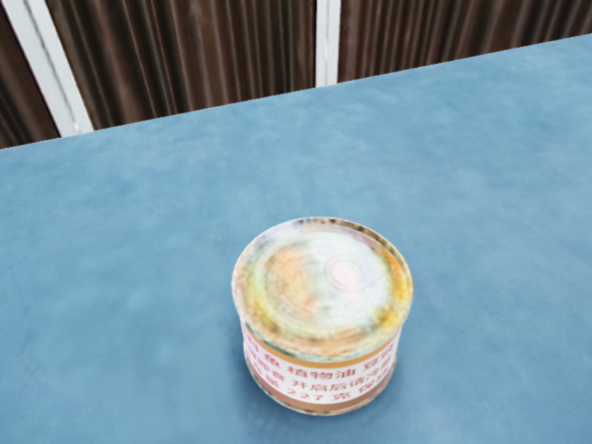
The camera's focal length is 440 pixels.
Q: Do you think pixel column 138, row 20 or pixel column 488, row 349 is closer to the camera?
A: It's pixel column 488, row 349.
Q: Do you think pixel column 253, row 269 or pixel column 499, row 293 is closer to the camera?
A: It's pixel column 253, row 269.
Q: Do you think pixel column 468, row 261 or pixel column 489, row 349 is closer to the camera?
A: It's pixel column 489, row 349.
